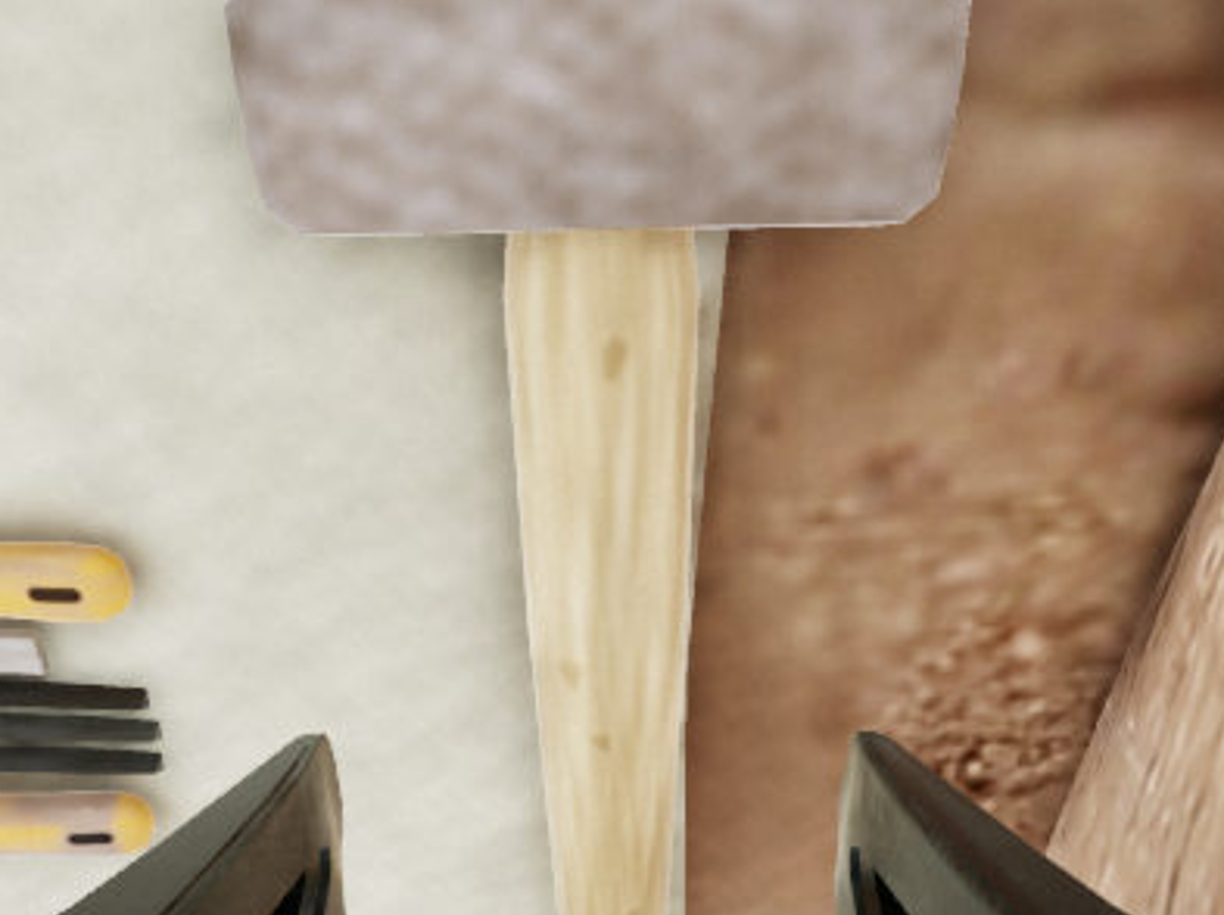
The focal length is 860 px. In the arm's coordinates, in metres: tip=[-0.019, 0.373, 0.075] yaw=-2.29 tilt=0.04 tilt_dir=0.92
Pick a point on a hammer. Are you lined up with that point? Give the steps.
Hammer: at (839, 42)
Where the gripper would land: (598, 518)
Offset right in the picture ≈ 0.032 m
Offset up in the picture ≈ 0.074 m
Picture right, in the arm's axes = (cos(yaw), sin(yaw)) = (cos(-2.29), sin(-2.29)) = (-0.659, -0.752)
Picture up, in the arm's axes = (-sin(yaw), cos(yaw)) = (0.752, -0.659)
Move = offset right · picture right + offset up · picture up = 0.032 · (-0.659, -0.752) + 0.074 · (0.752, -0.659) = (0.035, -0.073) m
New position = tip + move = (-0.019, 0.373) + (0.035, -0.073) = (0.016, 0.300) m
Distance to move = √(0.035² + (-0.073)²) = 0.081 m
Lined up (within 0.02 m)? 0.081 ≥ 0.02, so no
